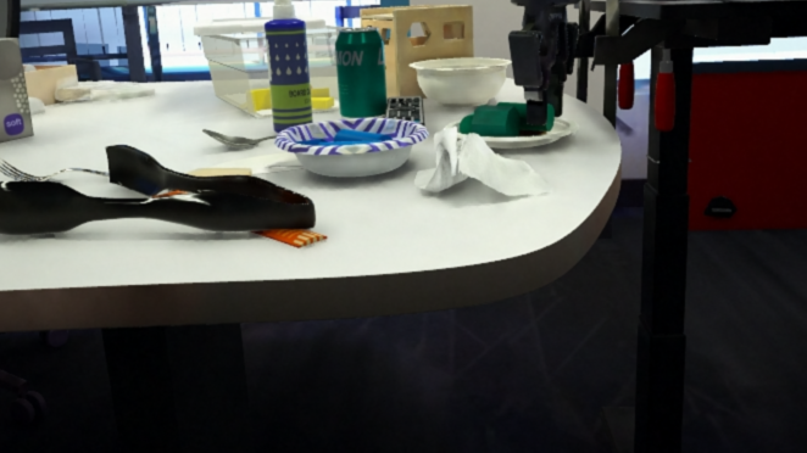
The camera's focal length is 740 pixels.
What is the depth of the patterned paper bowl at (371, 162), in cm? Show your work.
Real size ≈ 12.6 cm
Edges: (279, 147), (412, 147)
Apparent size = 412 - 279 = 133 px
Distance from the camera = focal length * real size / apparent size = 740 * 12.6 / 133 = 70.1 cm
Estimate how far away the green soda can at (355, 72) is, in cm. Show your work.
Real size ≈ 6.3 cm
Edges: (337, 74), (384, 71)
Apparent size = sqrt((384 - 337)^2 + (74 - 71)^2) = 47 px
Distance from the camera = focal length * real size / apparent size = 740 * 6.3 / 47 = 99.2 cm
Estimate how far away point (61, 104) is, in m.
1.297
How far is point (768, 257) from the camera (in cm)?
245.1
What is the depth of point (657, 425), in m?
1.127
